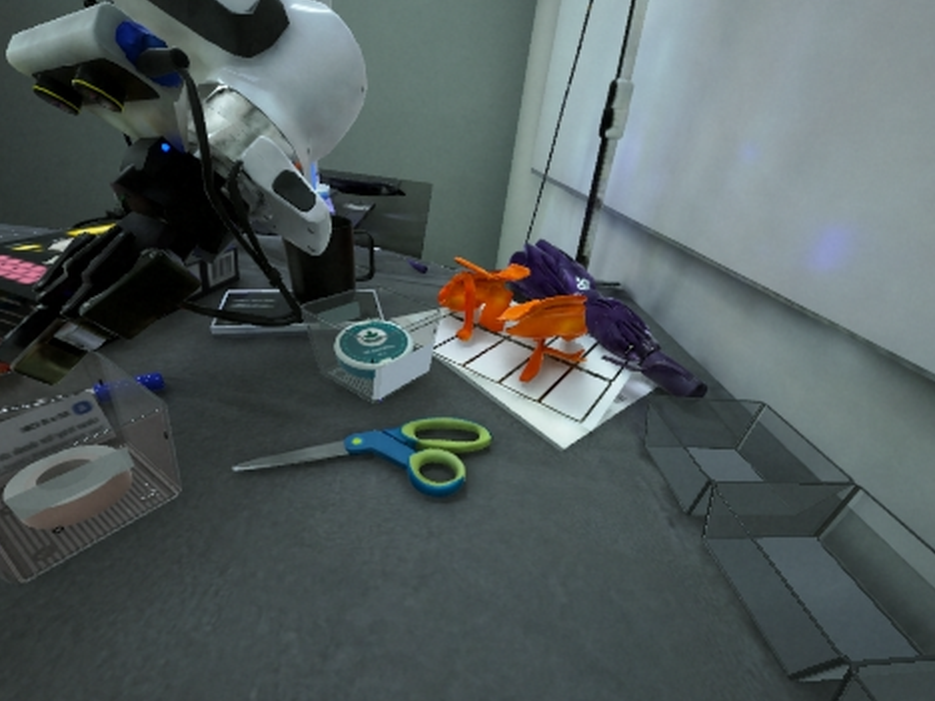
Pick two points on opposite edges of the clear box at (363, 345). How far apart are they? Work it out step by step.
Real size: about 12.7 cm
Endpoints: (317, 359), (439, 325)
Size in the image = sqrt((439 - 317)^2 + (359 - 325)^2) = 127 px
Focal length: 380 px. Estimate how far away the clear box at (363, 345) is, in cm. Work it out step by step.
Depth = focal length * real size / size in the image = 380 * 12.7 / 127 = 38.0 cm
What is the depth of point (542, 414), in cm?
39.5
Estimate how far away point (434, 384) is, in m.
0.419
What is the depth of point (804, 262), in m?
0.399
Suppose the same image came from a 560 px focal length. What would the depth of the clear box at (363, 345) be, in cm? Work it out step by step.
Depth = focal length * real size / size in the image = 560 * 12.7 / 127 = 56.0 cm
